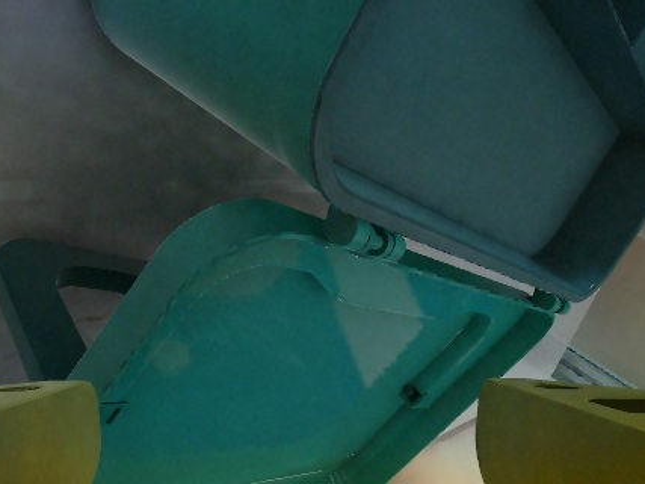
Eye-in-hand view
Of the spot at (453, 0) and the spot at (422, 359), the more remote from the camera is the spot at (422, 359).
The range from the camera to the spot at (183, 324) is 15.8 cm.
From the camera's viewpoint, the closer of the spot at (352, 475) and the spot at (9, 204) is the spot at (9, 204).
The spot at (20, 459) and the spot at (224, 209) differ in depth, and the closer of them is the spot at (20, 459).
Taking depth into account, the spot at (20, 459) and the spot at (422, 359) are 23.0 cm apart.
